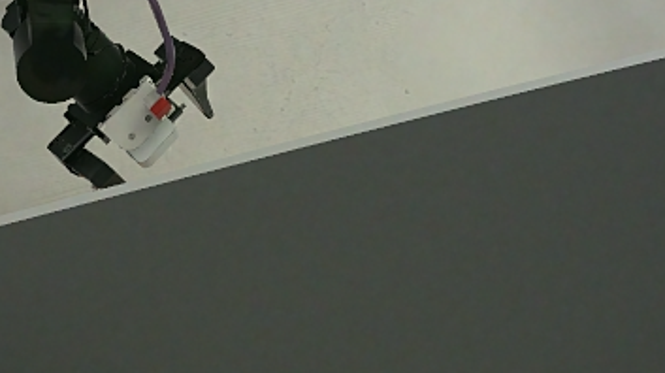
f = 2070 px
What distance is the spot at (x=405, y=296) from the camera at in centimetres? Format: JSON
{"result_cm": 118.4}
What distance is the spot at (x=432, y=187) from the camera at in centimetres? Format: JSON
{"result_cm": 107.5}
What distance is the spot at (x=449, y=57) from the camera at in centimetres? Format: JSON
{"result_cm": 216.2}
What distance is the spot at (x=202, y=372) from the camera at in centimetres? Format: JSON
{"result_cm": 116.7}
